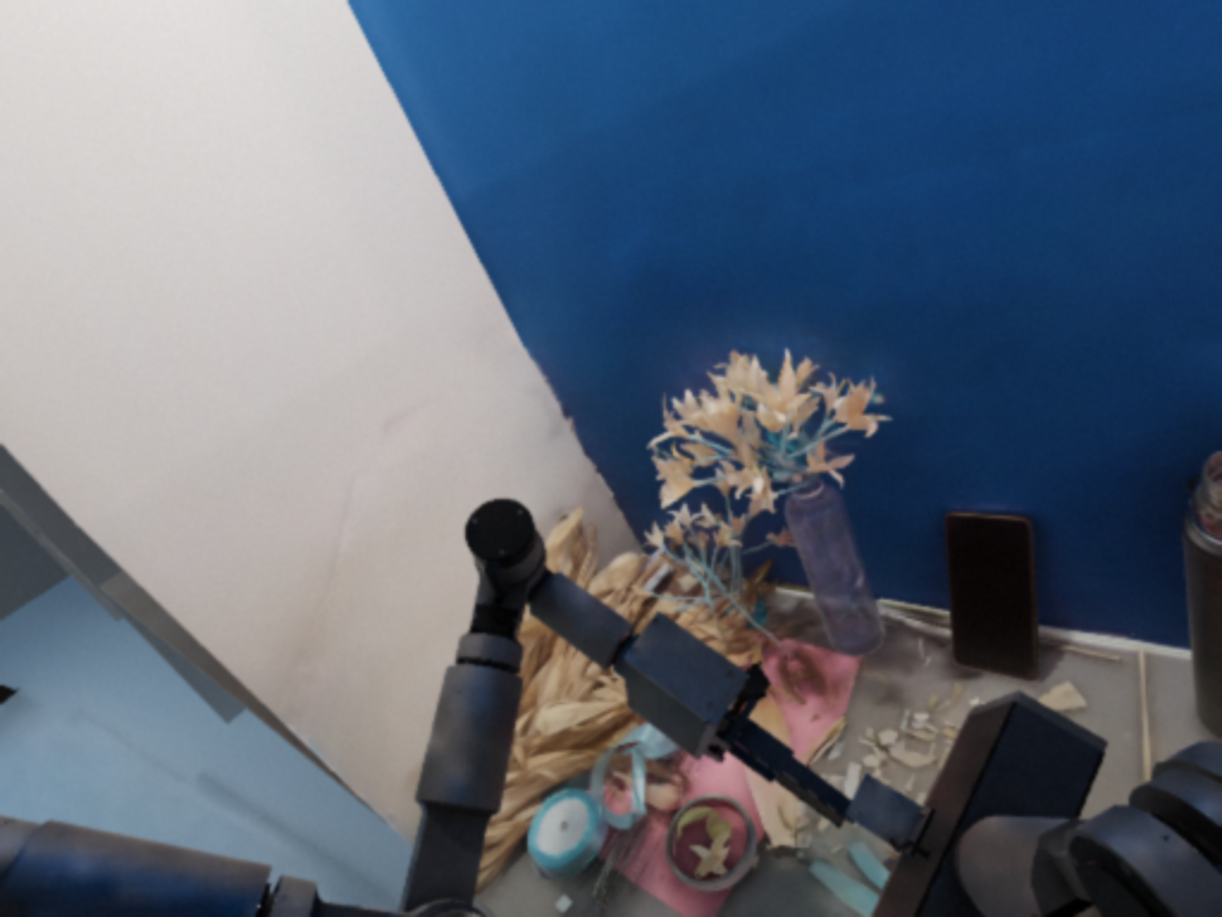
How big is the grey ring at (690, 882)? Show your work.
Physical size ≈ 9.1 cm
Edge pixels: (666, 842), (756, 842)
Size in the image = 756 - 666 = 90 px
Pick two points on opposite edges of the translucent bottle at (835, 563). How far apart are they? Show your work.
Physical size ≈ 6.0 cm
Edge pixels: (806, 573), (861, 555)
Size in the image = sqrt((861 - 806)^2 + (573 - 555)^2) = 58 px
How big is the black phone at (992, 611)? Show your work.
Physical size ≈ 16.7 cm
Edge pixels: (989, 513), (995, 673)
Size in the image = sqrt((995 - 989)^2 + (673 - 513)^2) = 160 px
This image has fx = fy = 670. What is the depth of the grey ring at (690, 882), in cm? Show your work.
Distance = focal length * physical size / size in the image = 670 * 9.1 / 90 = 67.7 cm
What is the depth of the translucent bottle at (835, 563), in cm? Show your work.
Distance = focal length * physical size / size in the image = 670 * 6.0 / 58 = 69.3 cm
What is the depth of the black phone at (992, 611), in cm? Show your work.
Distance = focal length * physical size / size in the image = 670 * 16.7 / 160 = 69.9 cm
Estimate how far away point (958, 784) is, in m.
0.348
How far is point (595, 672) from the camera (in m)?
0.833
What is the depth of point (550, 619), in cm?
55.9
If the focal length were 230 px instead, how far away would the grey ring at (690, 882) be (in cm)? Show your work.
Distance = focal length * physical size / size in the image = 230 * 9.1 / 90 = 23.3 cm
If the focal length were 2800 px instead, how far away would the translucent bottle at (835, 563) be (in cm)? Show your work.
Distance = focal length * physical size / size in the image = 2800 * 6.0 / 58 = 289.7 cm
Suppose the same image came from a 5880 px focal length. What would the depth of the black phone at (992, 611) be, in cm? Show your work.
Distance = focal length * physical size / size in the image = 5880 * 16.7 / 160 = 613.7 cm
